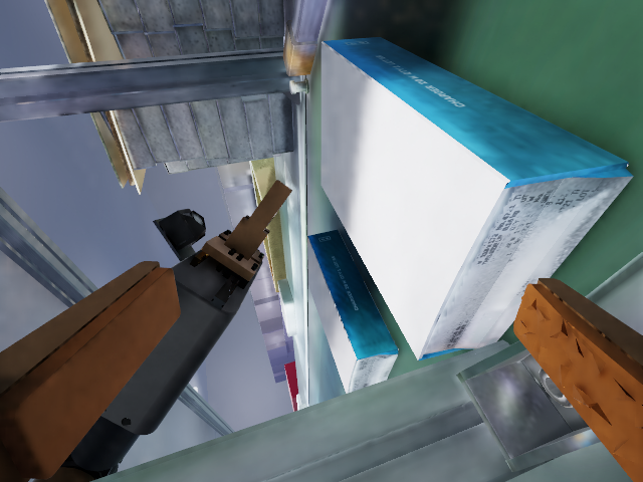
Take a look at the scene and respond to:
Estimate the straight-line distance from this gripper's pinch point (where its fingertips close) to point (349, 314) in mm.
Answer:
260

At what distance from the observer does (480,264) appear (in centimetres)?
11.2

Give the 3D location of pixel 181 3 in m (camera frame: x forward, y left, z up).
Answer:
(0.386, 0.176, 0.298)

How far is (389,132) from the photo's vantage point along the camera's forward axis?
13.8 centimetres

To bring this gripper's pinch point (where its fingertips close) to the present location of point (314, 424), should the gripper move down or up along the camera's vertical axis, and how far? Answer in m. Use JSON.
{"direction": "down", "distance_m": 0.061}

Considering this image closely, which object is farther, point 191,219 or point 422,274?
point 191,219

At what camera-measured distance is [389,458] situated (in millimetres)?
120

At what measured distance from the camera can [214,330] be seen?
6.62 inches

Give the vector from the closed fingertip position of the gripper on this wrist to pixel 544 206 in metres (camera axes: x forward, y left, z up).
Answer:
(0.030, -0.065, 0.023)

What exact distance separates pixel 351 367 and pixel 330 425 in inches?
7.54

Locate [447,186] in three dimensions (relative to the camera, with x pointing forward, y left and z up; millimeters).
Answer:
(107, -44, 19)

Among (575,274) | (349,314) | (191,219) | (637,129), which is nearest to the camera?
(637,129)

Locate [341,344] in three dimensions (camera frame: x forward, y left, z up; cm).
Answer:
(33.0, -2.1, -11.1)

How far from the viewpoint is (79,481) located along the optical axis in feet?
0.747

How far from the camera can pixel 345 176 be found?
207 mm

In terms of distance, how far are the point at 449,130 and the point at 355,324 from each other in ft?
0.780

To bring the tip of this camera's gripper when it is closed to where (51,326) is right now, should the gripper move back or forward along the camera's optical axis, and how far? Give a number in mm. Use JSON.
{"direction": "back", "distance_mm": 20}

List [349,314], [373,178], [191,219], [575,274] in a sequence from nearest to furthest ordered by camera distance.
[575,274]
[373,178]
[191,219]
[349,314]

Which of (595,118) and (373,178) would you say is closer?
(595,118)

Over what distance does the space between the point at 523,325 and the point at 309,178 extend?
0.462 m

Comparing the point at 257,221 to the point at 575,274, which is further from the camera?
the point at 257,221

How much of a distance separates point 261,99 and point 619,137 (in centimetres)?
47.6

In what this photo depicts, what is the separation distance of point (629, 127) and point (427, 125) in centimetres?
5.7

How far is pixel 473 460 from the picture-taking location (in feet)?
0.381

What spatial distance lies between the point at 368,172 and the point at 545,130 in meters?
0.081

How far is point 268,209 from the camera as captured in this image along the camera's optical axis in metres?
0.219

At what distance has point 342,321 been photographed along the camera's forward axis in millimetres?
311
